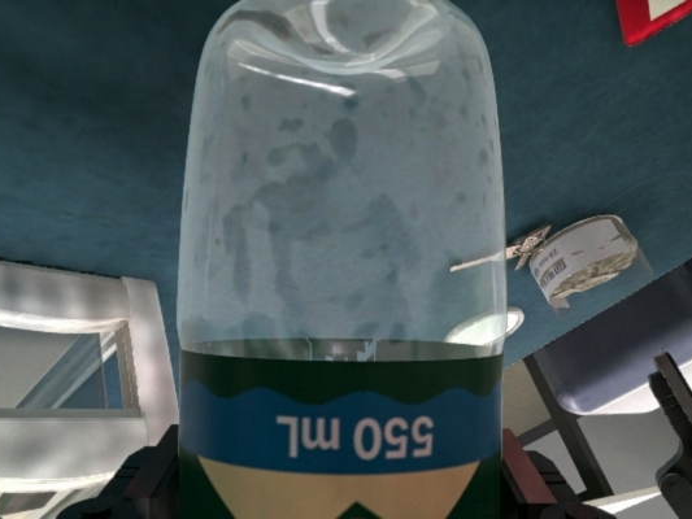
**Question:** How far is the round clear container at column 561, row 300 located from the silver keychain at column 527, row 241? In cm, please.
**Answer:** 4.1 centimetres.

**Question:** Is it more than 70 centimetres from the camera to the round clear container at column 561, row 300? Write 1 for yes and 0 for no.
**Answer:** 0

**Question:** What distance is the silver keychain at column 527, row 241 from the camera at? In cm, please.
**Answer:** 36.5 centimetres.

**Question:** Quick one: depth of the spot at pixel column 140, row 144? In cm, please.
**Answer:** 22.4 centimetres.

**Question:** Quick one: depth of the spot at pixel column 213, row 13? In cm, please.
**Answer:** 19.1 centimetres.

